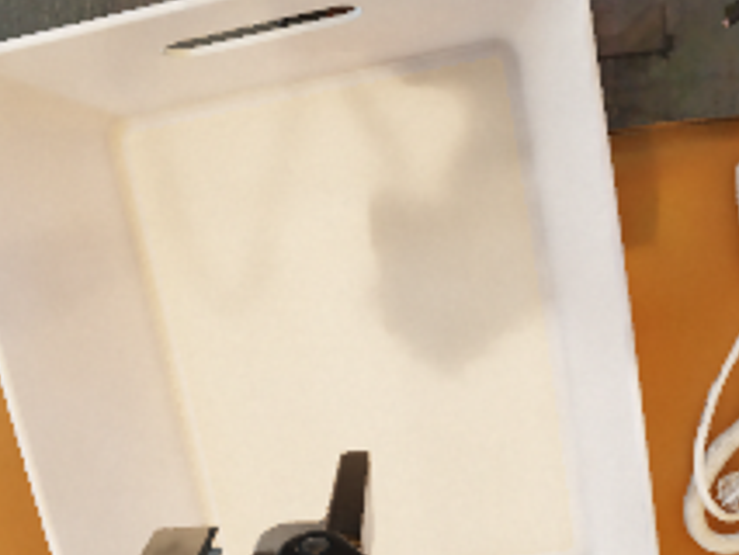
what is distance of the surface at (x=425, y=241) to the camera
Use a full sentence.
Answer:
The distance from the camera to the surface at (x=425, y=241) is 0.468 metres.
Compare the depth of the surface at (x=435, y=258) and the surface at (x=36, y=320); which is closer to the camera? Use a full sentence.
Answer:
The nearer to the camera, of the surface at (x=435, y=258) and the surface at (x=36, y=320), is the surface at (x=36, y=320).
Does the surface at (x=421, y=407) lie beyond 0.7 metres of the camera? Reply YES or NO.
Answer:
NO
is the surface at (x=255, y=147) further away than 0.64 metres from cam
Reply YES or NO.
Answer:
NO
So how far is the surface at (x=425, y=241) from the surface at (x=338, y=168)? Use a full sentence.
Answer:
The real-world distance between the surface at (x=425, y=241) and the surface at (x=338, y=168) is approximately 0.073 metres.
What's the camera depth reading for the surface at (x=338, y=168)? Use a full sentence.
Answer:
The surface at (x=338, y=168) has a depth from the camera of 0.468 metres.
What's the camera's distance to the surface at (x=296, y=171)? Use a full sentence.
Answer:
The surface at (x=296, y=171) lies at roughly 0.471 metres from the camera.
Now find how far the surface at (x=255, y=147) is from the surface at (x=435, y=258). Use a full sentence.
Answer:
The straight-line distance between the surface at (x=435, y=258) and the surface at (x=255, y=147) is 0.138 metres.
